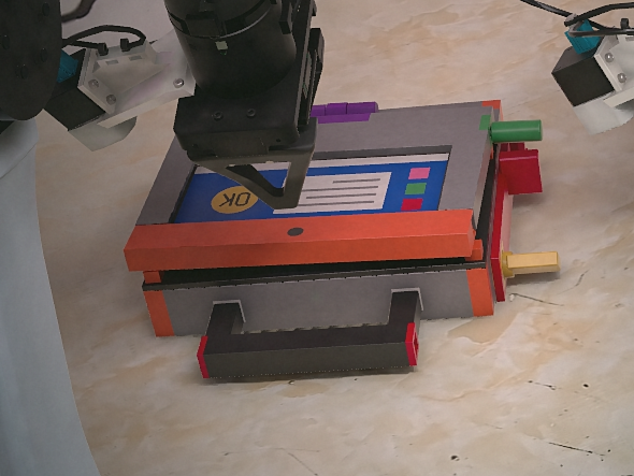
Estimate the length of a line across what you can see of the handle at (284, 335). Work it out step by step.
Real size ≈ 13.0 cm
Opposite edges: (201, 340), (419, 327)
Size in pixels = sqrt((419 - 201)^2 + (340 - 327)^2) = 218 px
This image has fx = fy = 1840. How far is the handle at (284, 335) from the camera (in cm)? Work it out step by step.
Distance from the camera = focal length * real size / size in pixels = 1840 * 13.0 / 218 = 109.7 cm
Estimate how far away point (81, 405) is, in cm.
109.4
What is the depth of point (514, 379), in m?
1.053
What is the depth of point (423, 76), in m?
1.355
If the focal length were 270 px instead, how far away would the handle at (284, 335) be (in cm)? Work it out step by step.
Distance from the camera = focal length * real size / size in pixels = 270 * 13.0 / 218 = 16.1 cm
